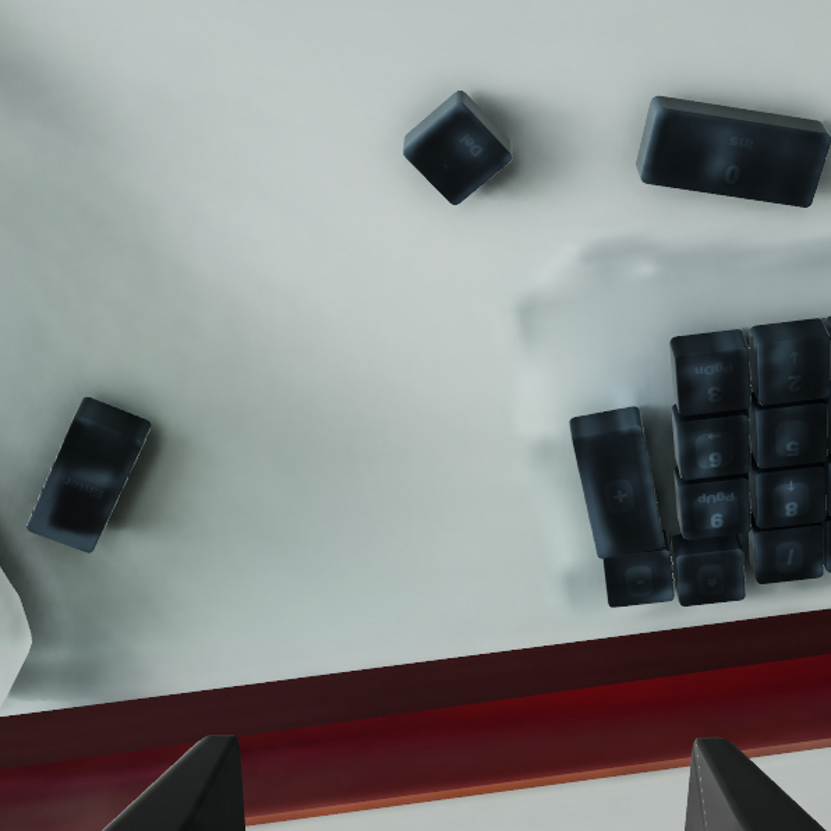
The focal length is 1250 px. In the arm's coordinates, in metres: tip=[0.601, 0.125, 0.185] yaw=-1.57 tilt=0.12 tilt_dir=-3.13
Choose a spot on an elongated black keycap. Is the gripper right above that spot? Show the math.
Elongated black keycap: at (75, 501)
Spot straight below the gripper: (467, 167)
Error right in the image ~ -0.086 m
Error up in the image ~ -0.081 m
Image right, in the arm's axes = (cos(yaw), sin(yaw)) = (cos(-1.57), sin(-1.57)) = (0.001, -1.000)
Image up, in the arm's axes = (-sin(yaw), cos(yaw)) = (1.000, 0.001)
Move = error right * image right + error up * image up = -0.086 * (0.001, -1.000) + (-0.081) * (1.000, 0.001) = (-0.081, 0.086) m
Target = tip + move = (0.601, 0.125) + (-0.081, 0.086) = (0.520, 0.211) m
Length of the move = sqrt((-0.081)**2 + 0.086**2) = 0.118 m
Lined up (within 0.02 m)? 0.118 >= 0.02, so no
